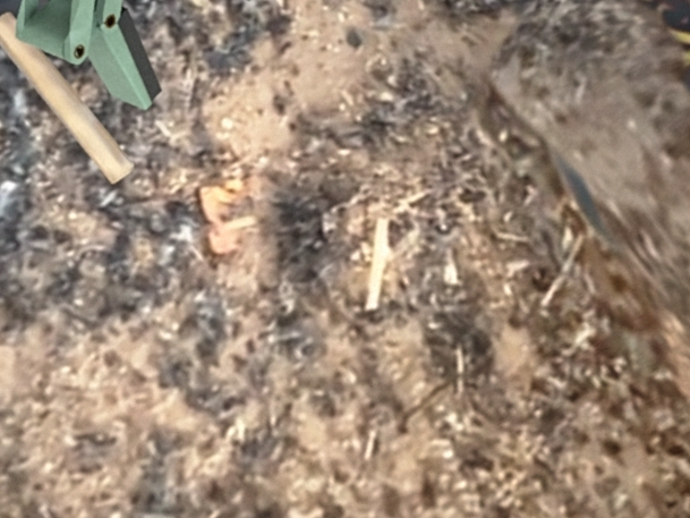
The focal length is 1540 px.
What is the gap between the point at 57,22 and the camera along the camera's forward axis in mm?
636

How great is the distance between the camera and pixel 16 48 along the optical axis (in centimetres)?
86.9

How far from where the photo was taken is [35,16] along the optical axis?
0.642 meters

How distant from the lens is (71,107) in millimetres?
860

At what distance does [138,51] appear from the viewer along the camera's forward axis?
2.190ft

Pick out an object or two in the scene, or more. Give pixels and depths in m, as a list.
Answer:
- wooden stick (105,147): 0.854 m

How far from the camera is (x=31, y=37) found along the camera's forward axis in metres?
0.638
